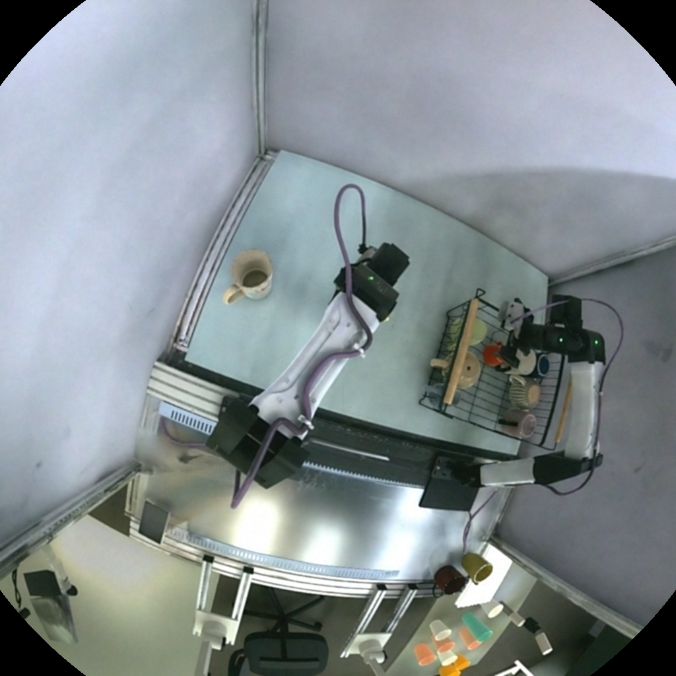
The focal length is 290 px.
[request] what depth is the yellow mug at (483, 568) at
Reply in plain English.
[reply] The yellow mug at (483, 568) sits about 704 millimetres away.
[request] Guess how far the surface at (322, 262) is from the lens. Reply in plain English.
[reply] I'd say 769 millimetres.
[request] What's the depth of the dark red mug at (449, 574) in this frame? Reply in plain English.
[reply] Somewhere near 689 millimetres.
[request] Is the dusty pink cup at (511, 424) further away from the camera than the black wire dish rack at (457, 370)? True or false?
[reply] true
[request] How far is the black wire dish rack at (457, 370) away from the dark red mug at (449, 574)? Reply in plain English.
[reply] The distance is about 730 millimetres.
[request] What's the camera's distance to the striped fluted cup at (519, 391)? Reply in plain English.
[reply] I'd estimate 762 millimetres.
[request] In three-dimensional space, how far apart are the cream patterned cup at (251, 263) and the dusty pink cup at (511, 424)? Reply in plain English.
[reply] My estimate is 851 millimetres.
